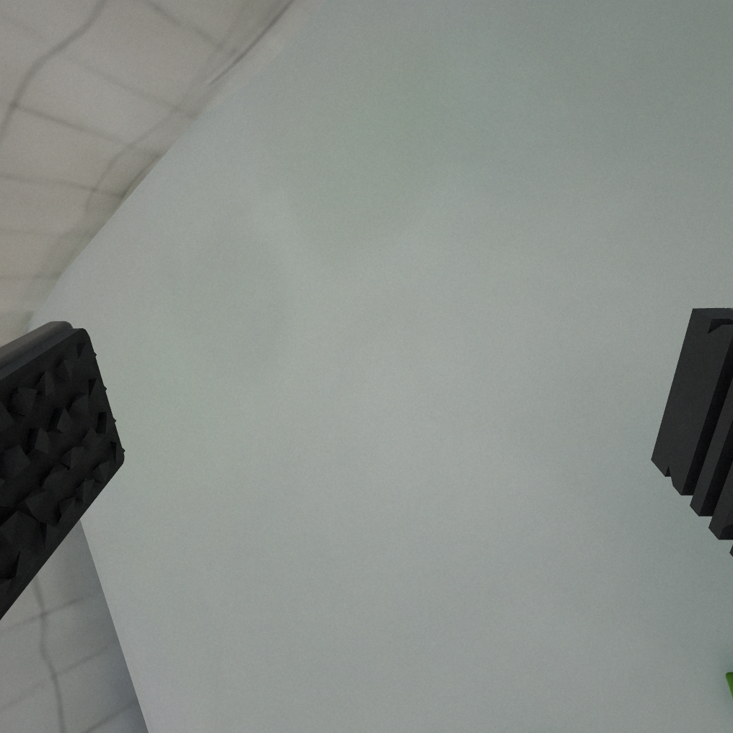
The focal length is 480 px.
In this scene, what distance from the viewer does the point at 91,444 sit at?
6.5cm

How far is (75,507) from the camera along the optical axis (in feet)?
0.204

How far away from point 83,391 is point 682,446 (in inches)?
3.19

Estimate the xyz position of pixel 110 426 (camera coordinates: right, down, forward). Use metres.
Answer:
(-0.037, 0.009, 0.069)

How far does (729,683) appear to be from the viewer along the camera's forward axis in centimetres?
16.0

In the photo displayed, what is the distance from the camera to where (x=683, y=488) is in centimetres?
6.5

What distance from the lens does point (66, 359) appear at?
0.061m

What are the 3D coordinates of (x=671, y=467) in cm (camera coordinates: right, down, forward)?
(4.3, 1.4, 6.7)

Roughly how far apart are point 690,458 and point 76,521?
3.19 inches

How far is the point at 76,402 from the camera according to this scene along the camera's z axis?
0.202 feet

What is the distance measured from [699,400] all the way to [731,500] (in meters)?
0.013

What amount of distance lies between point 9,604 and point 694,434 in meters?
0.083

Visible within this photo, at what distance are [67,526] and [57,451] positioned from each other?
1.0 cm

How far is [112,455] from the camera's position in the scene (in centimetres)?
7.0

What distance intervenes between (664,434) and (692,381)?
0.033 ft

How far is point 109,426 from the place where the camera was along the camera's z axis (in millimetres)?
69

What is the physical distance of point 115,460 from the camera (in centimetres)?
7.0

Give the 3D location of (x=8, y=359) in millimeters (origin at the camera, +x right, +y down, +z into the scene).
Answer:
(-41, -1, 55)
